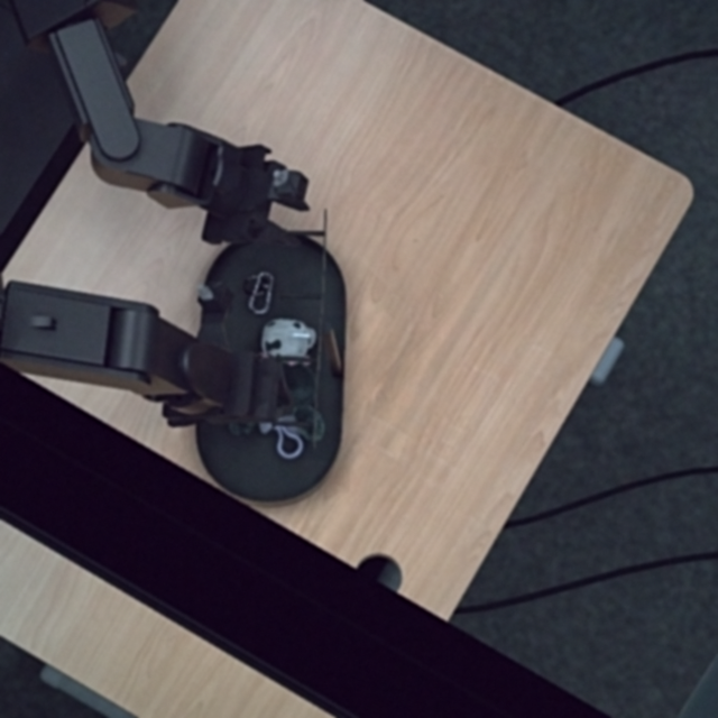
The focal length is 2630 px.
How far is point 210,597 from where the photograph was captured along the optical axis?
98.2 cm

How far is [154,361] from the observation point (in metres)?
2.50

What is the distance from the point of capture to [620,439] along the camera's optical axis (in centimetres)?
340.9

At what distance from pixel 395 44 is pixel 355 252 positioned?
0.24m

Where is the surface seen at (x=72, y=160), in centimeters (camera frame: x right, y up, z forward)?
(-36.5, 25.2, 334.1)

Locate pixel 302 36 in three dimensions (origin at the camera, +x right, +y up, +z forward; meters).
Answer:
(-0.062, 0.353, 2.873)

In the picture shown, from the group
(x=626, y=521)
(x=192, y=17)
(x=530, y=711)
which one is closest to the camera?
(x=530, y=711)

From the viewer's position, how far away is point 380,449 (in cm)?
275.3

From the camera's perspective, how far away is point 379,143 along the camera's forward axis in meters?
2.84

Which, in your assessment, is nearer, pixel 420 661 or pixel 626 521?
pixel 420 661

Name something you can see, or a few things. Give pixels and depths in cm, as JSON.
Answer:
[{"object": "silver carabiner keychain", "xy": [255, 294], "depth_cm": 277.6}]

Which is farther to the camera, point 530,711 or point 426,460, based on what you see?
point 426,460

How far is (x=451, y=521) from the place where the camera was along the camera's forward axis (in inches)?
107.62

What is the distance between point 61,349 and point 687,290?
1222mm

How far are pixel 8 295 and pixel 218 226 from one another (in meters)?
0.30

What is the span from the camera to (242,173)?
105.37 inches

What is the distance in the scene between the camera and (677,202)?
282.4 cm

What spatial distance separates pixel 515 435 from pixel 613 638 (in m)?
0.67
